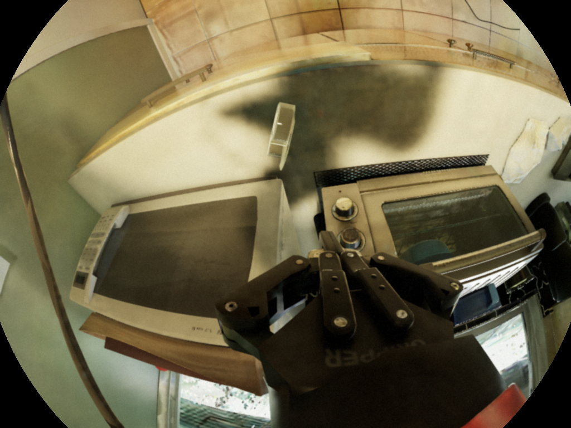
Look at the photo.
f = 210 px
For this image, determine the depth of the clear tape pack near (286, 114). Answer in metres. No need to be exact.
Roughly 0.26 metres.
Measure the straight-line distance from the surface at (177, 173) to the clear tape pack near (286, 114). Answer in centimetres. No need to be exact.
approx 27 centimetres
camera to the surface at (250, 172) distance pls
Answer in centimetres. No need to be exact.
40 centimetres from the camera.
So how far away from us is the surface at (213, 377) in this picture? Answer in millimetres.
Close to 216 millimetres.
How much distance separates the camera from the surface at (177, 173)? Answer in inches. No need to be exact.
That's 16 inches.
